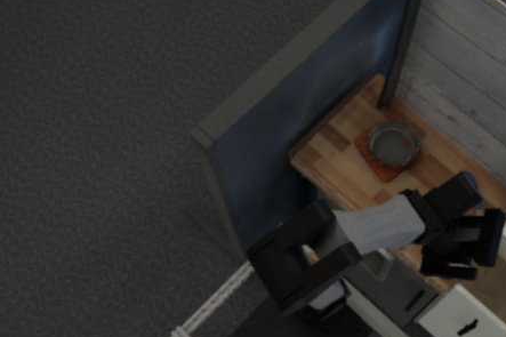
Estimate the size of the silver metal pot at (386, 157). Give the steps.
Real size ~ 9.9 cm
Opposite edges: (372, 128), (412, 158)
Apparent size = sqrt((412 - 372)**2 + (158 - 128)**2) = 50 px
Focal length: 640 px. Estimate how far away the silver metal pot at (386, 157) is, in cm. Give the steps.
Distance = focal length * real size / apparent size = 640 * 9.9 / 50 = 126.7 cm
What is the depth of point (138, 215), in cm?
185.9
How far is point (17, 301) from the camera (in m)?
1.775
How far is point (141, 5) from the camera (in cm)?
209.4
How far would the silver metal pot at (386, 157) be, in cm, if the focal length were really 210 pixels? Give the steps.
Distance = focal length * real size / apparent size = 210 * 9.9 / 50 = 41.6 cm
